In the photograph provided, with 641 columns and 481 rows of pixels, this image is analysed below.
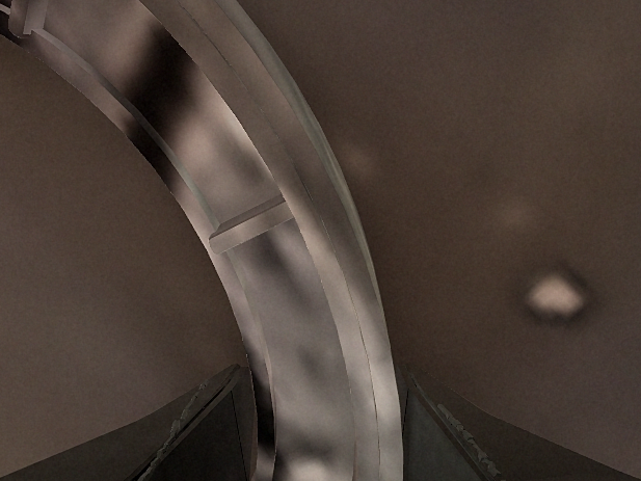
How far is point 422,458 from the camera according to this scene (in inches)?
3.36

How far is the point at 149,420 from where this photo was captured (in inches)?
3.03

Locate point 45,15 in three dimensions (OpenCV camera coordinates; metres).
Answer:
(-0.033, -0.027, 0.090)

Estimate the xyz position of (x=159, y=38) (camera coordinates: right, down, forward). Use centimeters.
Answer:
(-2.0, -2.5, 9.0)

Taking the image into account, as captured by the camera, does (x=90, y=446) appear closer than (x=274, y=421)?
Yes

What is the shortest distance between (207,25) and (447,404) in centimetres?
5.0

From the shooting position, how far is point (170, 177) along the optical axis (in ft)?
0.301

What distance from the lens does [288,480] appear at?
10.8 cm

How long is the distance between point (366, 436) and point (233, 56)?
50mm

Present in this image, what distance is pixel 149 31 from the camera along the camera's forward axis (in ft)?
0.296

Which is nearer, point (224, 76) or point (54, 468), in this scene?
point (54, 468)

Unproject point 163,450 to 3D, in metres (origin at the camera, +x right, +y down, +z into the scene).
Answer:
(-0.014, 0.019, 0.066)

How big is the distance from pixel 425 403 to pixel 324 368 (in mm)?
21

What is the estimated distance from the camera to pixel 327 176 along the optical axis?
0.280 feet

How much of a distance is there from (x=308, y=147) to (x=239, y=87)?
1.0cm

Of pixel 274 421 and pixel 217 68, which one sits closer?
pixel 217 68

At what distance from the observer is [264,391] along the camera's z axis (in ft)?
0.328

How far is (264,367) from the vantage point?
99 mm

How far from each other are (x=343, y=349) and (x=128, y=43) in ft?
0.152

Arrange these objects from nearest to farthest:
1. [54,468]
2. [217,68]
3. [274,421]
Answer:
1. [54,468]
2. [217,68]
3. [274,421]

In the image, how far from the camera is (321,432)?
106 mm

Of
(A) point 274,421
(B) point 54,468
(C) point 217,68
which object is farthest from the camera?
(A) point 274,421
